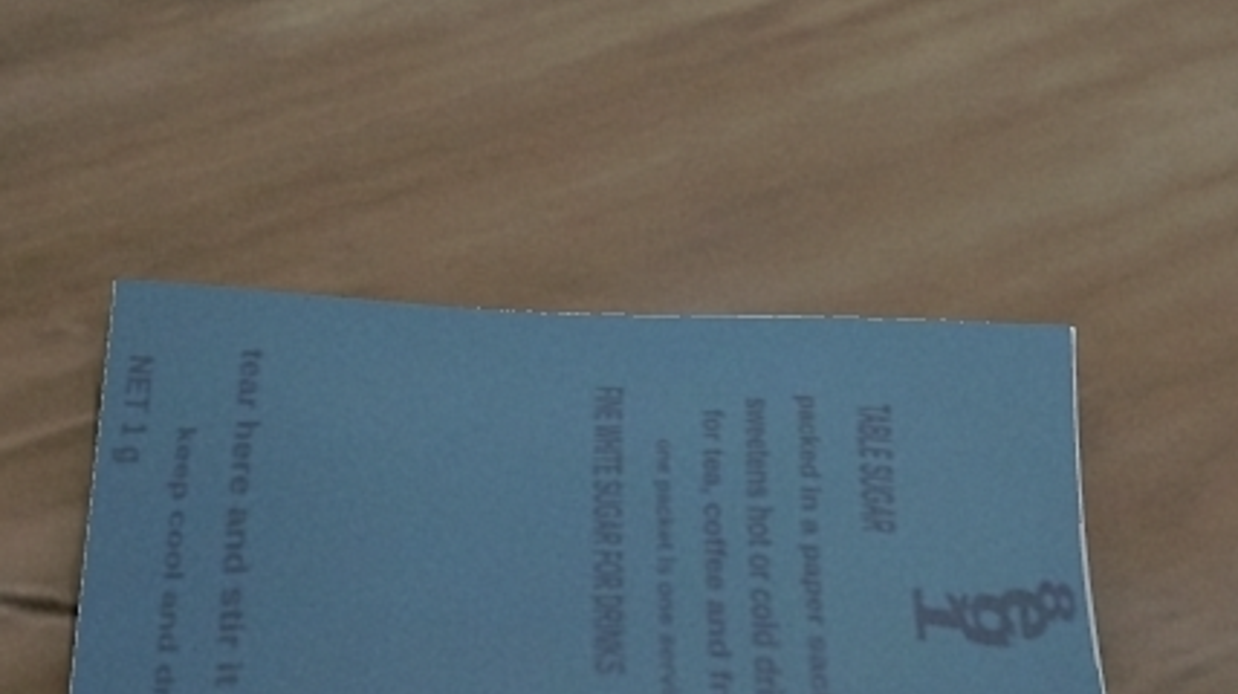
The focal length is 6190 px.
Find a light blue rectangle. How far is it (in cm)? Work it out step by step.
Position in the image: (423, 516)
Opposite edges: (84, 555), (1090, 589)
Size in the image = √((1090 - 84)² + (589 - 555)²) = 1007 px
Real size ≈ 7.6 cm
Depth = focal length · real size / size in the image = 6190 · 7.6 / 1007 = 46.7 cm
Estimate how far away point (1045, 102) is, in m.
0.533
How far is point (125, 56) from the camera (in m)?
0.523
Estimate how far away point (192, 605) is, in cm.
46.1
